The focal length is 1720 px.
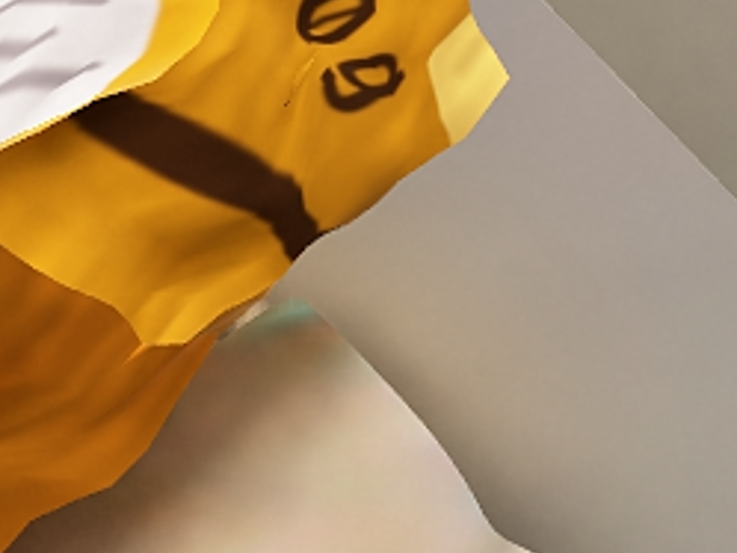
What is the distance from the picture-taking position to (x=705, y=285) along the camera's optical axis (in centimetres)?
27.7

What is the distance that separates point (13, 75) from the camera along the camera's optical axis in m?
0.199

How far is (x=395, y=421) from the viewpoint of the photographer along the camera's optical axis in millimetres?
235

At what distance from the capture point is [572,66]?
31.8 cm

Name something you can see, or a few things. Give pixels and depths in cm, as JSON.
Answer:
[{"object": "yellow package", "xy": [102, 214], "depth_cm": 18.4}]

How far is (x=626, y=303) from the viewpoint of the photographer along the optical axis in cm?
27.1

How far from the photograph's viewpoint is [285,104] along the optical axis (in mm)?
198

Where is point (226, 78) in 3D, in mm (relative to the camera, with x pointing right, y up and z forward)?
(-16, 22, 190)

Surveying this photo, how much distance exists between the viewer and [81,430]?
189 mm

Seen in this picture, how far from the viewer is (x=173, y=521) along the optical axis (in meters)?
0.220
